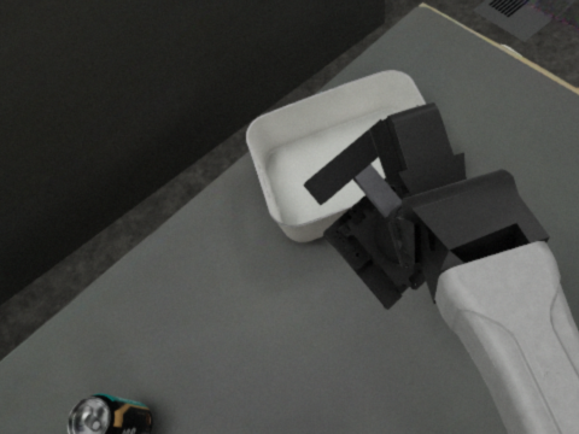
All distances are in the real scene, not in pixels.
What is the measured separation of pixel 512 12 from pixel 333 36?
72.9 cm

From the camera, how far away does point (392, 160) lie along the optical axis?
1.237 ft

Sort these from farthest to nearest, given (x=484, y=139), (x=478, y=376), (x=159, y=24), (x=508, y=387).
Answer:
(x=159, y=24)
(x=484, y=139)
(x=478, y=376)
(x=508, y=387)

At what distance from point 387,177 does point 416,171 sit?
0.038 m

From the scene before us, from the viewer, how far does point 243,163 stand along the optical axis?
88.3cm

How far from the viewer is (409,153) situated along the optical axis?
352mm

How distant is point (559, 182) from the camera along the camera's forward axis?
759 millimetres

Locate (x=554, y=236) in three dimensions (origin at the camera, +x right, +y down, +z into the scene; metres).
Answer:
(0.401, 0.030, 0.724)

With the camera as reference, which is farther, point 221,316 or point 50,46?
point 50,46

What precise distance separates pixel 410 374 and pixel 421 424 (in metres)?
0.066

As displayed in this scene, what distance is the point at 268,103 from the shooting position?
189.0 centimetres

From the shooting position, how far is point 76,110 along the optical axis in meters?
1.403

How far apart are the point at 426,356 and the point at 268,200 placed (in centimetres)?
31.9

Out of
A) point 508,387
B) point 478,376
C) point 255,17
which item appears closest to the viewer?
point 508,387

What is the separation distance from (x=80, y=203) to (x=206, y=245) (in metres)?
0.988

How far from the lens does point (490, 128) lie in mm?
824

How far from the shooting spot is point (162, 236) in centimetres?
84.7

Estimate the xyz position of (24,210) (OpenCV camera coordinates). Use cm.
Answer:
(-78.9, -2.0, 153.0)

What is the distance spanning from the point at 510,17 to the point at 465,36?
1200 millimetres

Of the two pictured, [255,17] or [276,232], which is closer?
[276,232]

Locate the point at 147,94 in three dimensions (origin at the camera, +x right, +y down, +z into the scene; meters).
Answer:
(-0.425, -0.368, 1.515)

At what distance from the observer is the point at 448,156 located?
35.0cm

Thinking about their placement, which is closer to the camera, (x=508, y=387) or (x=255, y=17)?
(x=508, y=387)
